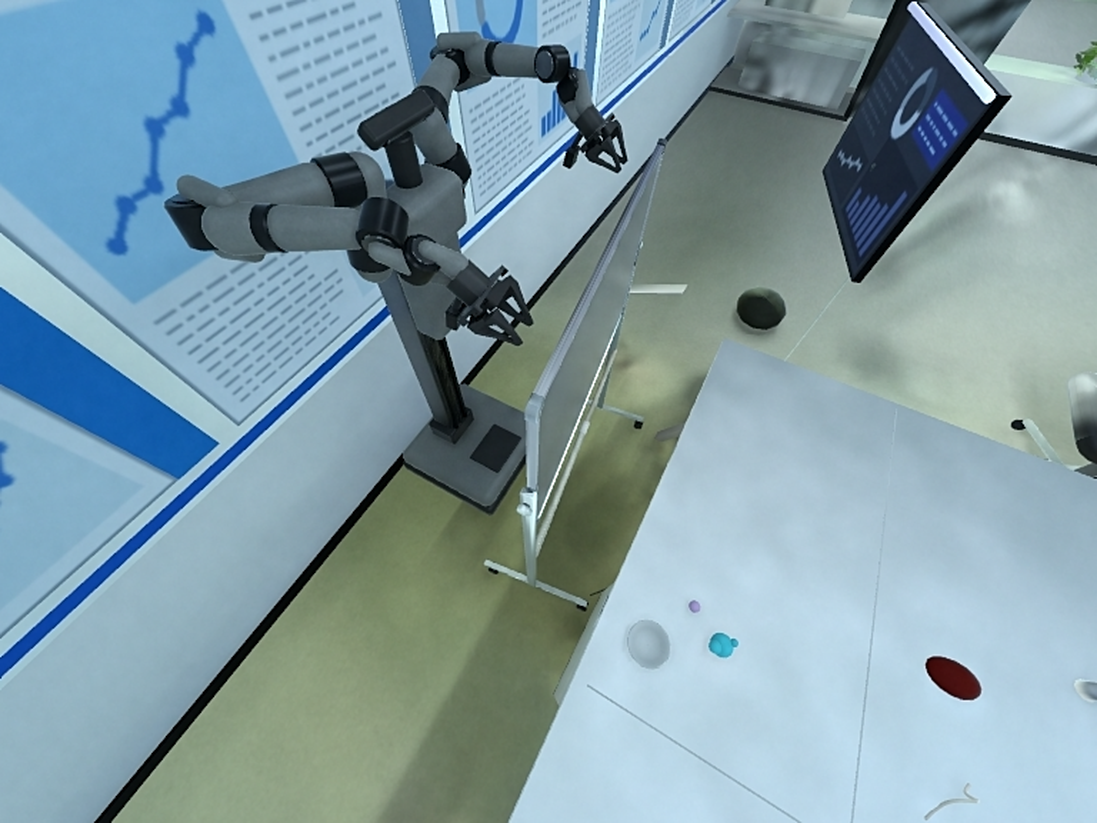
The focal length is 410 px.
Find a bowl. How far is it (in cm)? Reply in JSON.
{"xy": [642, 649], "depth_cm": 95.8}
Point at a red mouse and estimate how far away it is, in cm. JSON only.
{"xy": [959, 687], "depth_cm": 90.7}
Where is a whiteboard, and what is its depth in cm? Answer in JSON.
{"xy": [546, 406], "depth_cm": 66.8}
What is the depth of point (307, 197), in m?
0.69
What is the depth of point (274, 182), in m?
0.66
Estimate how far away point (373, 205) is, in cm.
55.0
